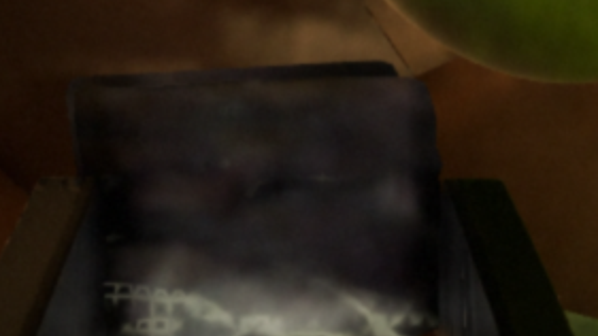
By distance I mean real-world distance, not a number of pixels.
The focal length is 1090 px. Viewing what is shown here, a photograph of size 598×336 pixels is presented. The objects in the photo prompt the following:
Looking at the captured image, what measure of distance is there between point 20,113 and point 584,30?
11.8 centimetres

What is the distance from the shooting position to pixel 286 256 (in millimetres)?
131

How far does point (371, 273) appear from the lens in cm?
13.1

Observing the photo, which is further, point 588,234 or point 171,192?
point 588,234

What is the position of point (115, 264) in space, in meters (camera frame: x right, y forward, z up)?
(-0.022, 0.130, -0.011)

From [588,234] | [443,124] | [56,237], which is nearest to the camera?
[56,237]

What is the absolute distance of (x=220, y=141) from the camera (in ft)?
0.424

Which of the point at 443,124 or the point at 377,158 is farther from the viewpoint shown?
the point at 443,124

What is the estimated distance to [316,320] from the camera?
0.432ft

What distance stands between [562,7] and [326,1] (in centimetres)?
7.4

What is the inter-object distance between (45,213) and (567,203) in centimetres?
8.9

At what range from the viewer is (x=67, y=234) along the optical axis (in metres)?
0.114

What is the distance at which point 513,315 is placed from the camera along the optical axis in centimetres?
10.2

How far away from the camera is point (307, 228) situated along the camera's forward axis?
0.429 feet

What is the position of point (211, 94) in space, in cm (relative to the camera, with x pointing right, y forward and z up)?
(-1.0, 12.9, 0.9)

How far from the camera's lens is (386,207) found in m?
0.131

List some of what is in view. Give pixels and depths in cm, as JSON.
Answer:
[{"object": "small bag", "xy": [241, 317], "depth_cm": 13.1}]

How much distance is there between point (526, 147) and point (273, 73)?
0.065m
